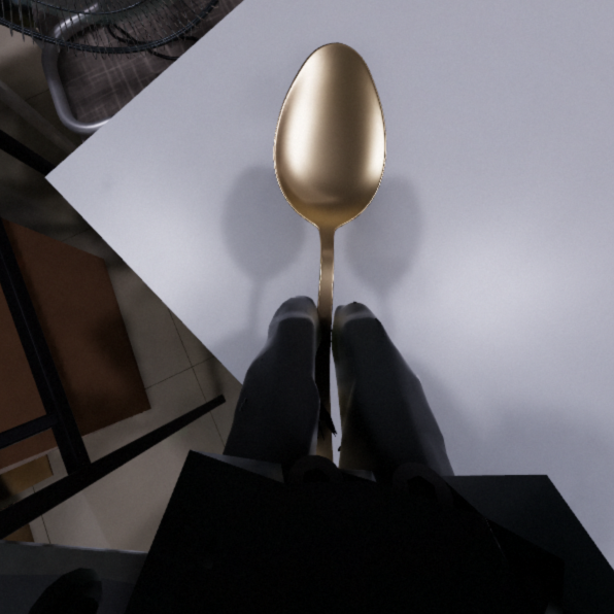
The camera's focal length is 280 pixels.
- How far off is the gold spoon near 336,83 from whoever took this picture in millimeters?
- approx. 111 millimeters
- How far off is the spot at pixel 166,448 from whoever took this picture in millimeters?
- approx. 857 millimeters
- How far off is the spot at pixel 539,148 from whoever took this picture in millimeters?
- approx. 167 millimeters
